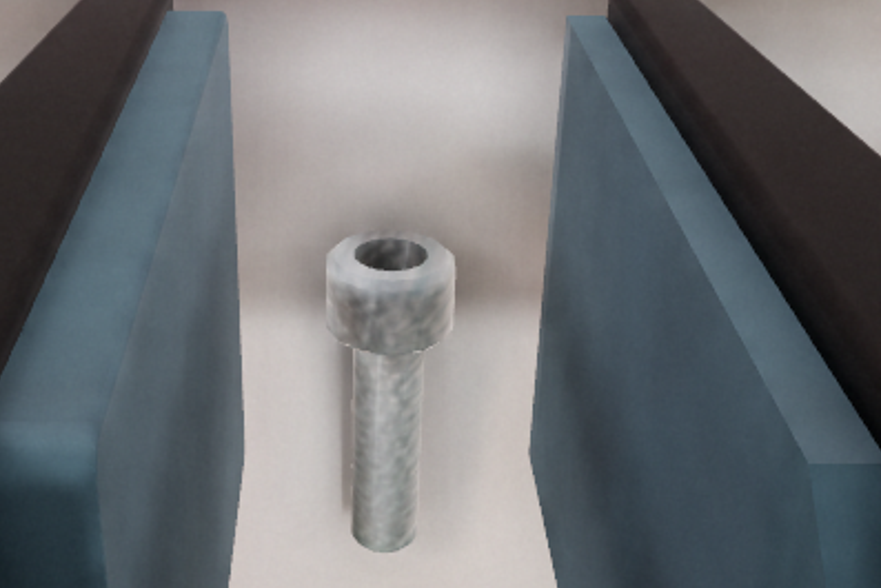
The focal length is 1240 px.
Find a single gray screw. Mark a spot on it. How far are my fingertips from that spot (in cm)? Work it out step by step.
Where the fingertips would meet: pixel (386, 251), depth ≈ 7.1 cm
Single gray screw: pixel (391, 311), depth ≈ 8.9 cm
Forward = object depth - fingertip depth = 8.9 - 7.1 = 1.8 cm
Right of the fingertips ≈ 0.1 cm
Down from the fingertips ≈ 0.5 cm
Total distance = √(forward² + right² + down²) = √(1.8² + 0.1² + 0.5²) = 1.9 cm
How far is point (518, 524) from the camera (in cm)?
10.6
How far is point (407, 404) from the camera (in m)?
0.095
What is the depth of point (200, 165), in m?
0.053
